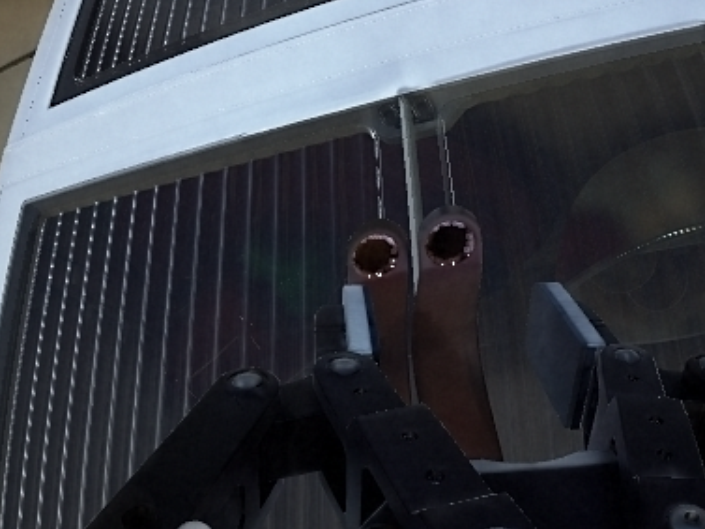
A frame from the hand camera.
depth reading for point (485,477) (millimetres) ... 93
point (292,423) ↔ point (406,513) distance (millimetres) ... 39
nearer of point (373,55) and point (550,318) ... point (550,318)
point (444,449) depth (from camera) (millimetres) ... 90
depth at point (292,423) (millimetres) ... 114
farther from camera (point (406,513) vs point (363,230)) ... point (363,230)
